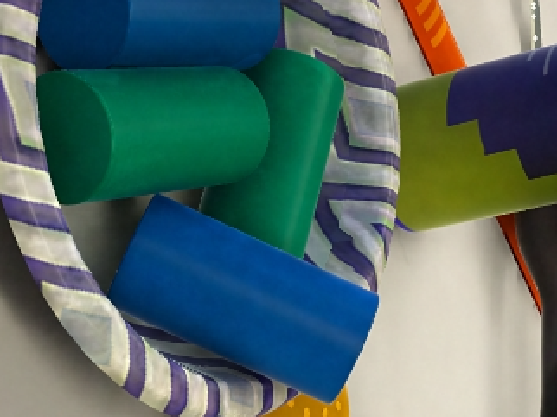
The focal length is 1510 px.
Question: How far is the blue cylinder at pixel (x=243, y=314) from the green cylinder at pixel (x=213, y=128), in centimetres? Roughly is fine. Tell me briefly.
Answer: Just about 4 cm.

Question: From where this photo was taken, how far away is the point at (x=154, y=277), in centimetres? Roughly is fine. Tell me briefly.
Answer: The depth is 35 cm.

Question: Depth reading at the blue cylinder at pixel (x=243, y=314), in centimetres? Roughly is fine. Tell me briefly.
Answer: Depth: 35 cm.

